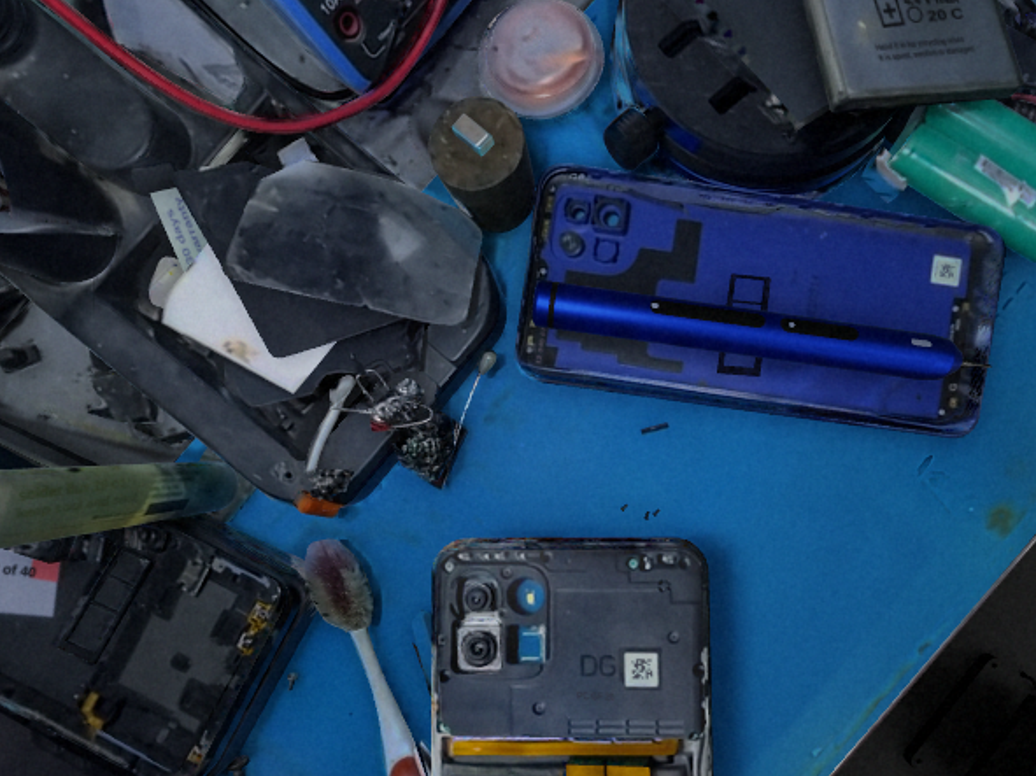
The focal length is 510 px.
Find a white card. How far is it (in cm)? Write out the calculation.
Position in the image: (207, 312)
Edges: (178, 279), (306, 376)
Size in pixels = √((306 − 178)² + (376 − 279)²) = 161 px
Physical size ≈ 4.9 cm
Distance from the camera = focal length × physical size ÷ size in pixels = 510 × 4.9 ÷ 161 = 15.5 cm
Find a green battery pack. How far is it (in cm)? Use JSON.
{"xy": [973, 179], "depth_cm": 17.8}
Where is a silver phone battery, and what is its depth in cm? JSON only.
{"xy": [903, 27], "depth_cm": 15.7}
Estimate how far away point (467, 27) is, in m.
0.201
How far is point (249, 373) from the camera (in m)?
0.164
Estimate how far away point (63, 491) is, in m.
0.126
